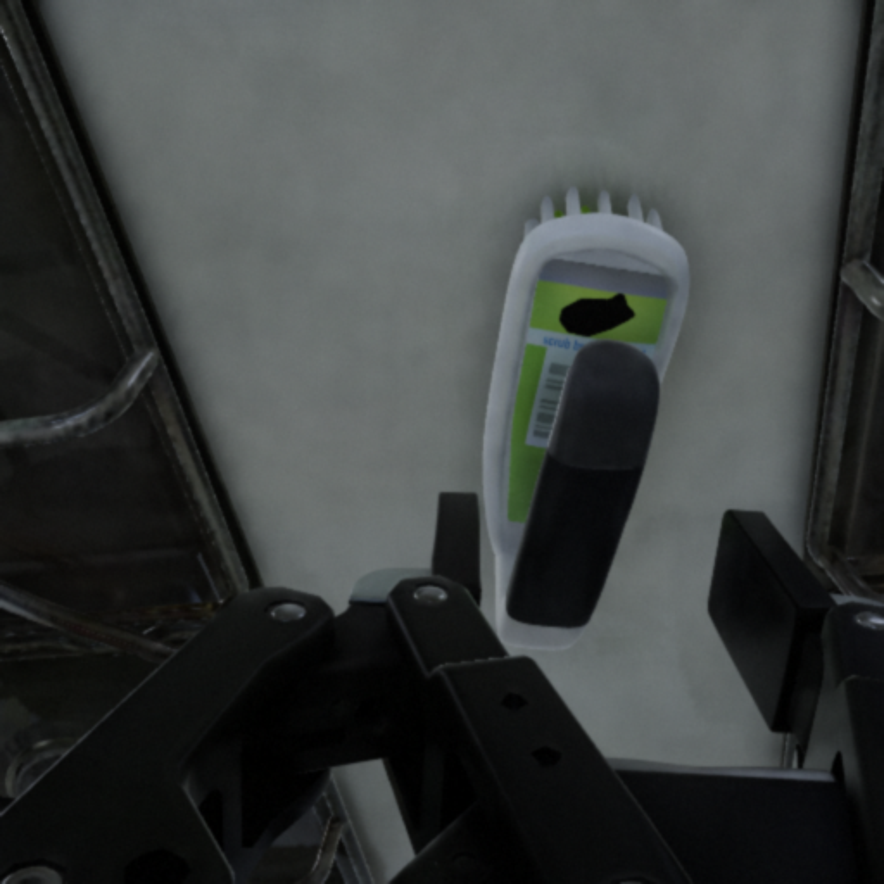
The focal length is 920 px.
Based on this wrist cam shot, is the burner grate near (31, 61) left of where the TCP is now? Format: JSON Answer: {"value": true}
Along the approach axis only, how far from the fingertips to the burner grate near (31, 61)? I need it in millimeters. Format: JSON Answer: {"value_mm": 54}
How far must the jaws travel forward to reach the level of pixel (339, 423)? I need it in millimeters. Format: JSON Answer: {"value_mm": 90}
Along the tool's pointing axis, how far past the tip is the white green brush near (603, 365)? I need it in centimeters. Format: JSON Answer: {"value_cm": 0.9}
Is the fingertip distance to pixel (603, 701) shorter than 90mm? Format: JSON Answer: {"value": false}
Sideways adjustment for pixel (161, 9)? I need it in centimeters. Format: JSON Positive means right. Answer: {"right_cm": -8.8}
